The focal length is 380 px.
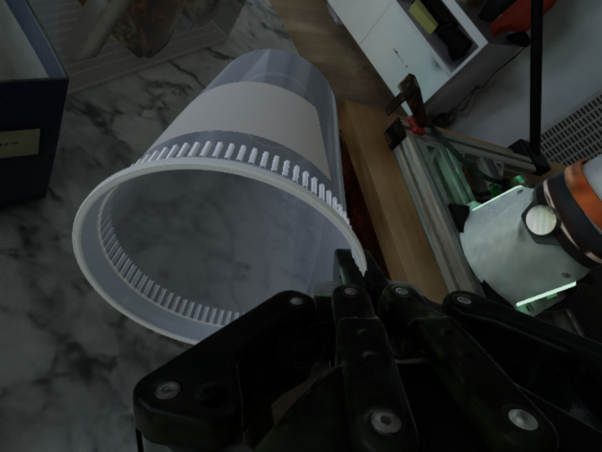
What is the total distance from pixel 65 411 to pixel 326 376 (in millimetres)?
227

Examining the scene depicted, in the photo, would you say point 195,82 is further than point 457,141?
No

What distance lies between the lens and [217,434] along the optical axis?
7.5cm

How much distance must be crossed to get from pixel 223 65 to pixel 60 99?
0.29 m

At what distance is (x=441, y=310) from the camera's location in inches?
4.86

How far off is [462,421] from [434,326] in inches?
0.97

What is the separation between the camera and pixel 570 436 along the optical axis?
0.08 metres

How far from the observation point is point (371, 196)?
1.883ft

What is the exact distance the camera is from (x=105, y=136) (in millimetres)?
345

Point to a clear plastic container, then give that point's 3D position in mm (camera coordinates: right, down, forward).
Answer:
(245, 148), at (-19, -27, 135)

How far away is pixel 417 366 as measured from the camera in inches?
3.71

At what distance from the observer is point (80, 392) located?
0.810 ft

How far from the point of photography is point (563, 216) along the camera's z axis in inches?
17.30

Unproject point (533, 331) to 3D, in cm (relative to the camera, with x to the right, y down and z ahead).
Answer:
(6.4, 2.9, 10.5)

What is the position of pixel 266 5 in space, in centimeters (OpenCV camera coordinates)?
(-5.4, -34.8, 60.4)

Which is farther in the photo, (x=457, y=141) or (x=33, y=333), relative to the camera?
(x=457, y=141)

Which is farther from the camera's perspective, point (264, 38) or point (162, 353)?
point (264, 38)

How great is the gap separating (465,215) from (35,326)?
1.753ft
